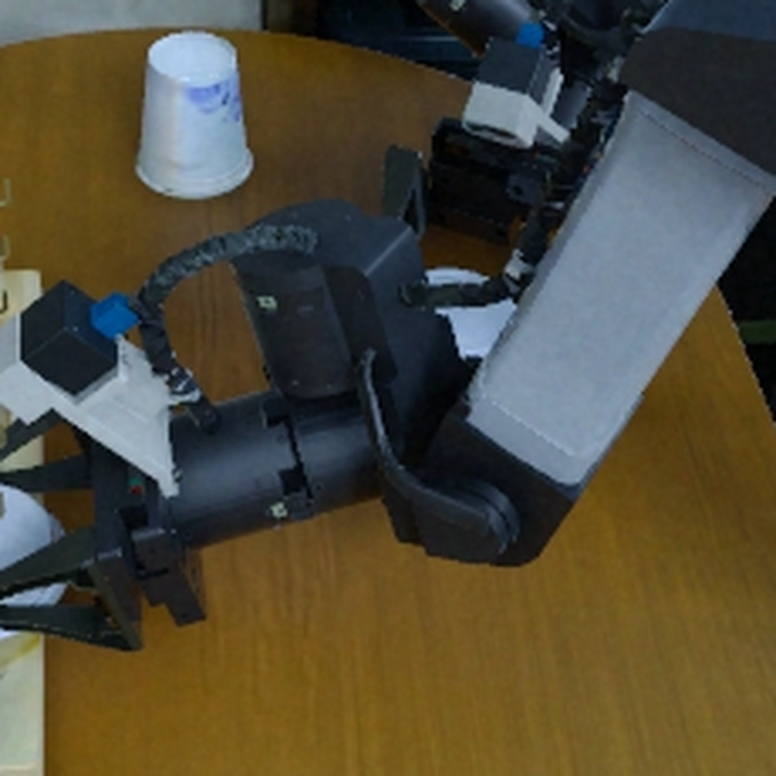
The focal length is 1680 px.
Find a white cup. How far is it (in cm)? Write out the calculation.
Pixel: (210, 156)
Opposite edges: (194, 33), (194, 199)
Size in pixels = 199 - 33 = 166 px
Real size ~ 9.6 cm
Distance from the camera = focal length * real size / size in pixels = 1680 * 9.6 / 166 = 97.2 cm
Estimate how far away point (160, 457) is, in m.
0.67
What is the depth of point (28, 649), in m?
0.70
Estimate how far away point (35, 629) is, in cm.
69.2
